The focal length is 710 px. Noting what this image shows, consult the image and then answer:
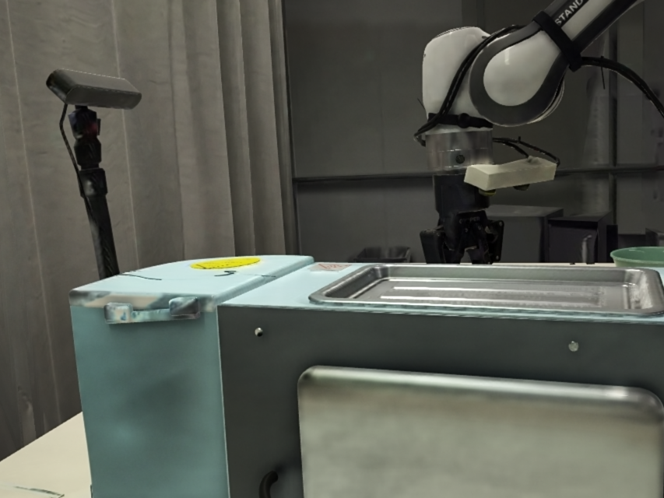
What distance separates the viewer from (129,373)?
542 millimetres

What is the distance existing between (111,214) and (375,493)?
98.0 centimetres

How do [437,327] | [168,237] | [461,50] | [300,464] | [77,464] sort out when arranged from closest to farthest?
[437,327] < [300,464] < [77,464] < [461,50] < [168,237]

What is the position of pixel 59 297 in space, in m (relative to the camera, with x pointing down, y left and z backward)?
(0.084, 0.472, -1.234)

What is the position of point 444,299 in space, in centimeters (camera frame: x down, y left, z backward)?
(3.6, -8.1, -51.3)

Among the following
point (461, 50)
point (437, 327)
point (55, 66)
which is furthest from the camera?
point (55, 66)

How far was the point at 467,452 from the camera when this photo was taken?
1.436 feet

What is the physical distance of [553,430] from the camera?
1.363 ft

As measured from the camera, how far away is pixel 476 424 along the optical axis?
0.432m

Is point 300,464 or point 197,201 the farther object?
point 197,201

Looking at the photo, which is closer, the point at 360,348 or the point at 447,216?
the point at 360,348

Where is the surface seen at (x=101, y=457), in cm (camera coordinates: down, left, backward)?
(16.6, 18.3, -56.7)

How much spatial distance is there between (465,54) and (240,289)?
1.665ft

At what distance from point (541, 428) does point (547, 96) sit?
0.480 metres

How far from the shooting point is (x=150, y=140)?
1457 mm

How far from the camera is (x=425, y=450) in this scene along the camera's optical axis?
448 millimetres

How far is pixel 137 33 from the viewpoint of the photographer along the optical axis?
1.413 meters

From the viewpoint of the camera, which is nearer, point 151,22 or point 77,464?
point 77,464

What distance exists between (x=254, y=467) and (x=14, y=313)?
71.8cm

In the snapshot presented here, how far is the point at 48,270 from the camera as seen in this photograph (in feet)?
3.978

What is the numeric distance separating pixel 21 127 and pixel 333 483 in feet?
2.811

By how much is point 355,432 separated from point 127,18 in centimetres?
116.2

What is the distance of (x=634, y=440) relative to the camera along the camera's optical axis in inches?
15.73
